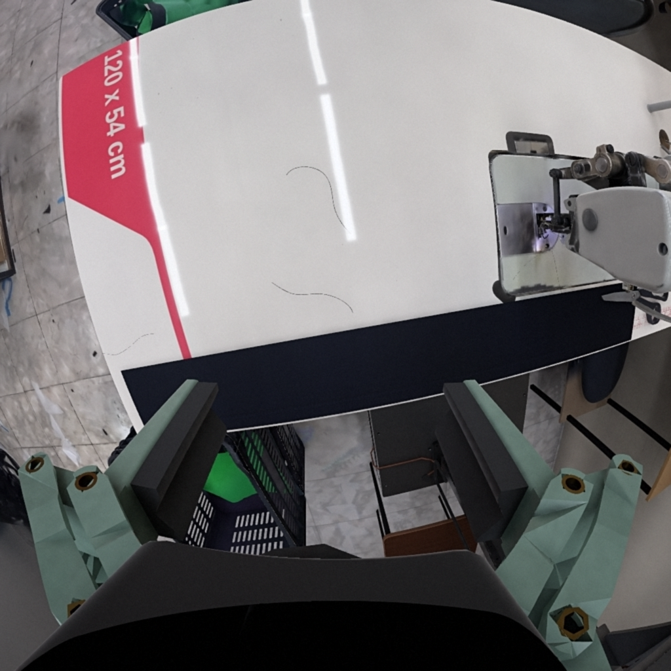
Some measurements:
Q1. Lateral offset, tool tip to the long dark fabric strip at 326,388 (inches)?
A1. left by 0.4 inches

Q2. How far ahead along the tool axis is the long dark fabric strip at 326,388 from the TCP?
a. 5.2 inches b. 16.5 inches c. 9.3 inches
A2. c.

Q3. Operator check: the white sewing machine at 578,221 left or right of TCP?
a. right b. left
A3. a.

